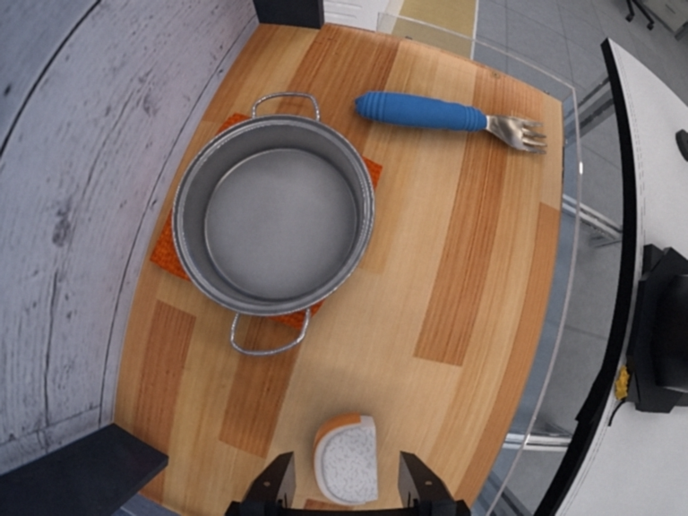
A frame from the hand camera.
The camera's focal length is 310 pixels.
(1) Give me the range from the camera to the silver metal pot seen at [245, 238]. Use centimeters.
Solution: 17.0 cm.
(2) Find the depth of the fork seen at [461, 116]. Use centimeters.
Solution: 17.0 cm.
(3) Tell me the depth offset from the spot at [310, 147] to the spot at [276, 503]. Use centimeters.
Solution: -8.0 cm.
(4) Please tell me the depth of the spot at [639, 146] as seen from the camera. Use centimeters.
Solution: 19.8 cm.
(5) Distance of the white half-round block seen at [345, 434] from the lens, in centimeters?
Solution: 14.6 cm.
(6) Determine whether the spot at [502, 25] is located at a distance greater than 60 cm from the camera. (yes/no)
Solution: Yes.
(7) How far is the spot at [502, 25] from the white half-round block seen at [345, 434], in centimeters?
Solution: 136.7 cm.
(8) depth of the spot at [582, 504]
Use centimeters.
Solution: 15.5 cm.
